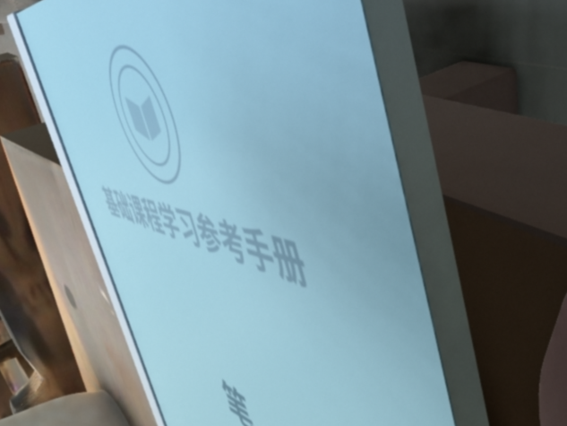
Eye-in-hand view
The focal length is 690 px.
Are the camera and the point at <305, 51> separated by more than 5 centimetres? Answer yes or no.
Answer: Yes
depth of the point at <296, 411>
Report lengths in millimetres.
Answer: Roughly 188 millimetres
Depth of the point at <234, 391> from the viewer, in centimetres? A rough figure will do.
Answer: Roughly 22 centimetres
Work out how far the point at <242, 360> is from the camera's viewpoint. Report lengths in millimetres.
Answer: Roughly 208 millimetres
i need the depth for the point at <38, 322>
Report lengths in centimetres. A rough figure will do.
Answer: Roughly 104 centimetres
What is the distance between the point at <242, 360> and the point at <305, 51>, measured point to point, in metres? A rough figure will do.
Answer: Roughly 0.11 metres
